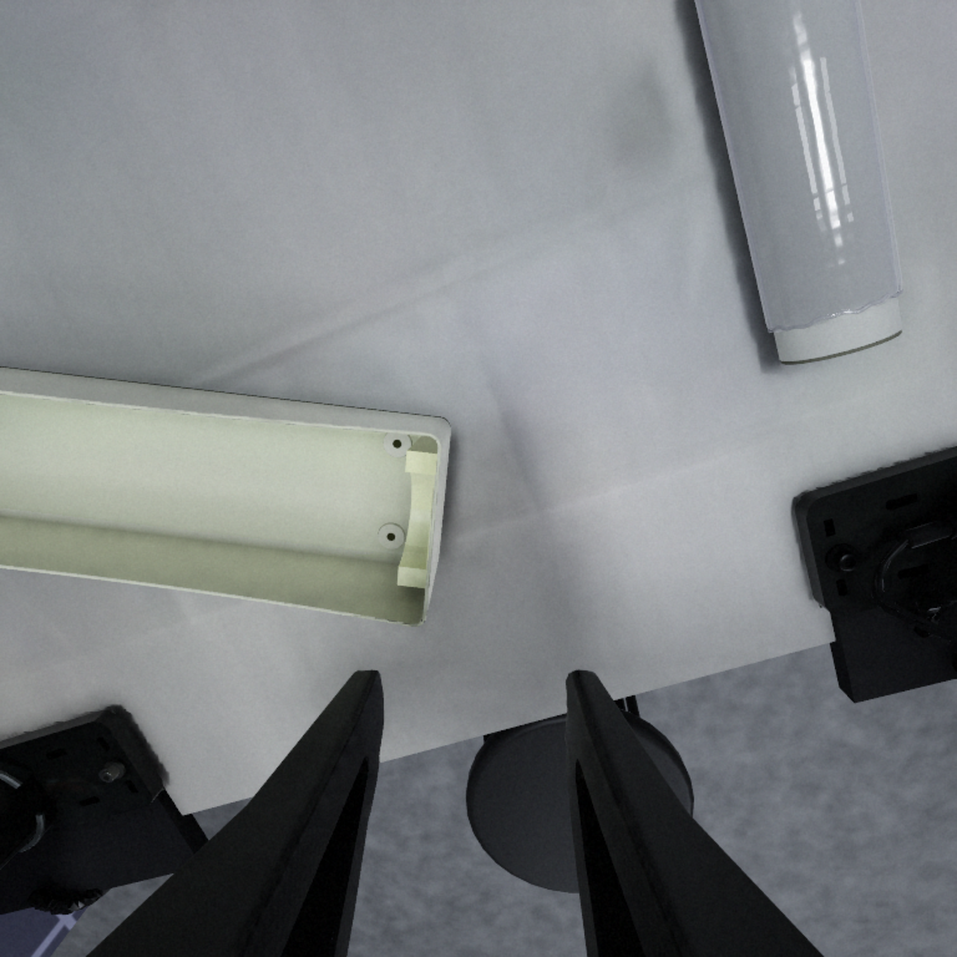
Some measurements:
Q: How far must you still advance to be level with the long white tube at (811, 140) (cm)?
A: 14.8 centimetres
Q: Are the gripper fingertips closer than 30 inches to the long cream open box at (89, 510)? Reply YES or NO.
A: YES
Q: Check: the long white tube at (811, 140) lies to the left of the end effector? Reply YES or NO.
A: NO
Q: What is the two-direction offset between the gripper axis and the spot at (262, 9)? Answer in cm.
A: Left: 9.9 centimetres / up: 16.5 centimetres
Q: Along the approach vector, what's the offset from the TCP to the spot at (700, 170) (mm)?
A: 195 millimetres
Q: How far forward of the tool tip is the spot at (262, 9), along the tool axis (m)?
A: 0.218 metres
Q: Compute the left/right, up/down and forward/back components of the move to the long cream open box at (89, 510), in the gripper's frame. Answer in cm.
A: Left: 22.1 centimetres / down: 6.0 centimetres / forward: 15.6 centimetres
